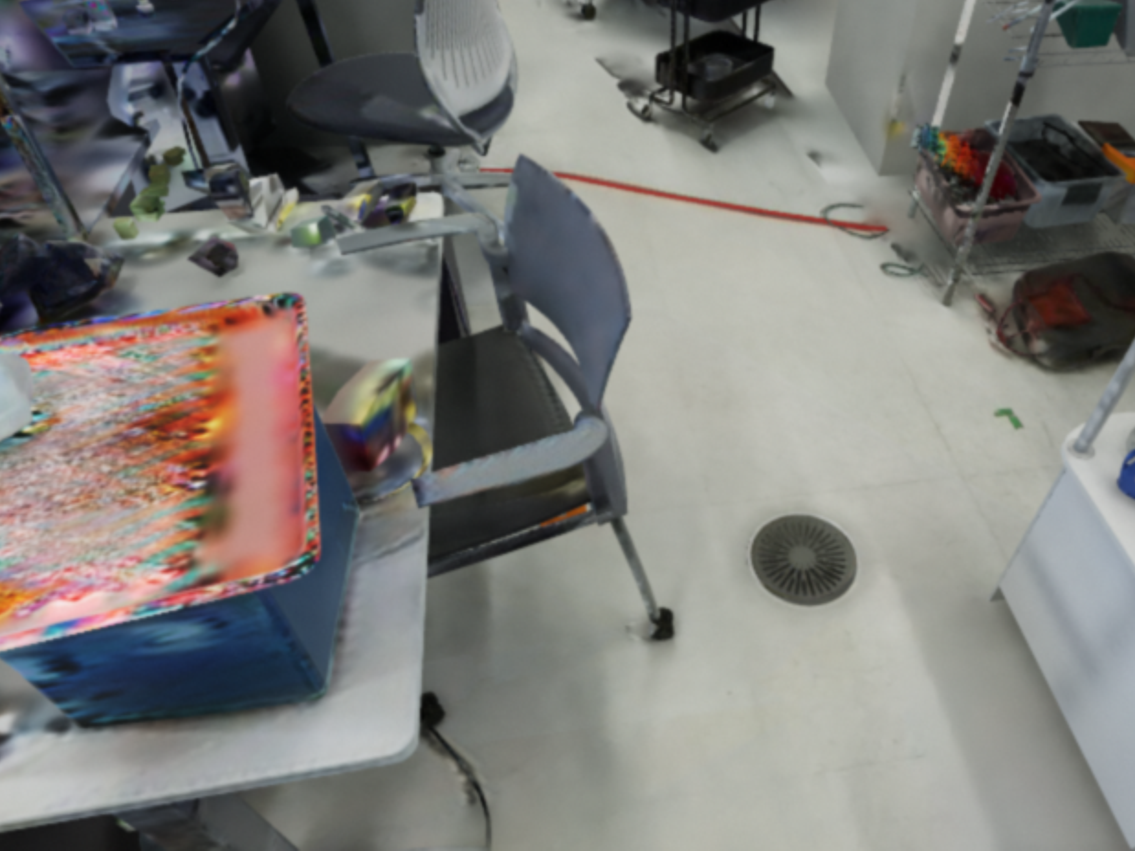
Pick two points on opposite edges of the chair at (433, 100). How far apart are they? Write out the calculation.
Actual size ≈ 62.8 cm
Opposite edges: (291, 91), (513, 106)
Apparent size = √((513 - 291)² + (106 - 91)²) = 223 px
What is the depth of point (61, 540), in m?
0.707
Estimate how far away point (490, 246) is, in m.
1.403
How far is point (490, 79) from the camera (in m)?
2.171
